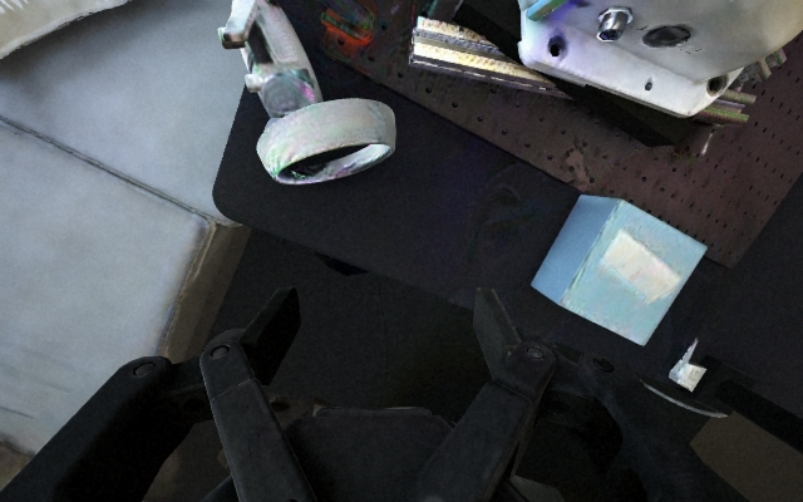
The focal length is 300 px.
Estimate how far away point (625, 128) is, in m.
0.250
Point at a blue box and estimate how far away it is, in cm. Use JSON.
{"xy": [600, 239], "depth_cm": 25.8}
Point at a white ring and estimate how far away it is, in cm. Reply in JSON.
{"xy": [340, 122], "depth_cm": 17.4}
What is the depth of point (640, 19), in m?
0.175
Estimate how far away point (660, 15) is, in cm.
16.8
